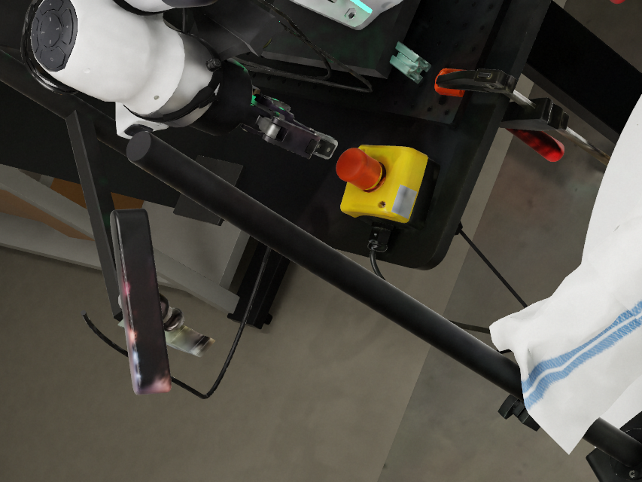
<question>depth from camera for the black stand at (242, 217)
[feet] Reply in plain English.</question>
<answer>The depth is 6.2 ft.</answer>
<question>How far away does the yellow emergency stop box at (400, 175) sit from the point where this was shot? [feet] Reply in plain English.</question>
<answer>8.0 ft from the camera.</answer>
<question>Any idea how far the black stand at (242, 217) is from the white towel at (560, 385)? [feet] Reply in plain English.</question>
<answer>~1.4 ft</answer>
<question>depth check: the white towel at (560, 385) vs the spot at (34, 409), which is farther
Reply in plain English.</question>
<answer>The spot at (34, 409) lies farther out.</answer>
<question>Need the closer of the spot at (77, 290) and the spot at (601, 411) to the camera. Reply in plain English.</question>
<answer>The spot at (601, 411) is nearer.</answer>
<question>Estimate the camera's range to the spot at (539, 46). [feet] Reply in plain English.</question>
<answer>I'd say 8.4 ft.</answer>
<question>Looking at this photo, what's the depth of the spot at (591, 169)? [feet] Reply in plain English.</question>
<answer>11.3 ft or so.</answer>
